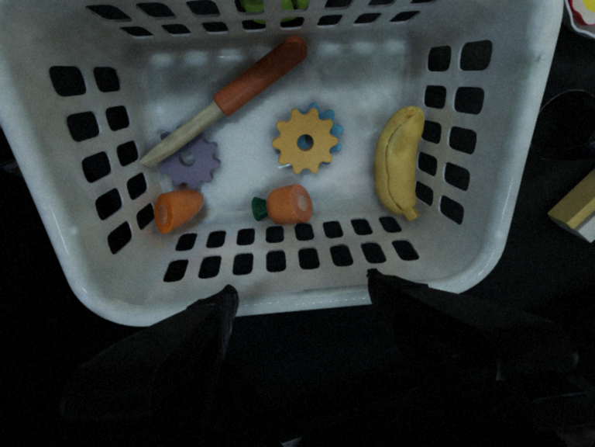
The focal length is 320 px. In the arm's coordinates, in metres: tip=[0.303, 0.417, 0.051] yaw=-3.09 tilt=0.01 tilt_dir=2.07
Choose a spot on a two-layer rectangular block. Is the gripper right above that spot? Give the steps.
Two-layer rectangular block: at (576, 209)
Where the gripper would land: (289, 196)
Error right in the image ≈ 0.265 m
Error up in the image ≈ -0.034 m
Image right, in the arm's axes = (cos(yaw), sin(yaw)) = (cos(-3.09), sin(-3.09)) = (-0.999, -0.052)
Image up, in the arm's axes = (-sin(yaw), cos(yaw)) = (0.052, -0.999)
Move = error right * image right + error up * image up = 0.265 * (-0.999, -0.052) + (-0.034) * (0.052, -0.999) = (-0.267, 0.020) m
New position = tip + move = (0.303, 0.417) + (-0.267, 0.020) = (0.036, 0.437) m
Distance to move = sqrt((-0.267)^2 + 0.020^2) = 0.268 m
Lined up (within 0.02 m)? 0.268 >= 0.02, so no
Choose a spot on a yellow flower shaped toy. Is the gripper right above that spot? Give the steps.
Yellow flower shaped toy: at (287, 131)
Where the gripper would land: (289, 196)
Error right in the image ≈ 0.002 m
Error up in the image ≈ 0.050 m
Image right, in the arm's axes = (cos(yaw), sin(yaw)) = (cos(-3.09), sin(-3.09)) = (-0.999, -0.052)
Image up, in the arm's axes = (-sin(yaw), cos(yaw)) = (0.052, -0.999)
Move = error right * image right + error up * image up = 0.002 * (-0.999, -0.052) + 0.050 * (0.052, -0.999) = (0.001, -0.050) m
New position = tip + move = (0.303, 0.417) + (0.001, -0.050) = (0.304, 0.367) m
Distance to move = sqrt(0.001^2 + (-0.050)^2) = 0.050 m
Lined up (within 0.02 m)? 0.050 >= 0.02, so no
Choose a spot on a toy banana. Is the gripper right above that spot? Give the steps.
Toy banana: at (386, 177)
Where the gripper would land: (289, 196)
Error right in the image ≈ 0.081 m
Error up in the image ≈ 0.011 m
Image right, in the arm's axes = (cos(yaw), sin(yaw)) = (cos(-3.09), sin(-3.09)) = (-0.999, -0.052)
Image up, in the arm's axes = (-sin(yaw), cos(yaw)) = (0.052, -0.999)
Move = error right * image right + error up * image up = 0.081 * (-0.999, -0.052) + 0.011 * (0.052, -0.999) = (-0.080, -0.015) m
New position = tip + move = (0.303, 0.417) + (-0.080, -0.015) = (0.223, 0.402) m
Distance to move = sqrt((-0.080)^2 + (-0.015)^2) = 0.081 m
Lined up (within 0.02 m)? 0.081 >= 0.02, so no
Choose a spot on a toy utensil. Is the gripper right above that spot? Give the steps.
Toy utensil: at (266, 73)
Where the gripper would land: (289, 196)
Error right in the image ≈ -0.010 m
Error up in the image ≈ 0.092 m
Image right, in the arm's axes = (cos(yaw), sin(yaw)) = (cos(-3.09), sin(-3.09)) = (-0.999, -0.052)
Image up, in the arm's axes = (-sin(yaw), cos(yaw)) = (0.052, -0.999)
Move = error right * image right + error up * image up = -0.010 * (-0.999, -0.052) + 0.092 * (0.052, -0.999) = (0.015, -0.091) m
New position = tip + move = (0.303, 0.417) + (0.015, -0.091) = (0.318, 0.326) m
Distance to move = sqrt(0.015^2 + (-0.091)^2) = 0.092 m
Lined up (within 0.02 m)? 0.092 >= 0.02, so no
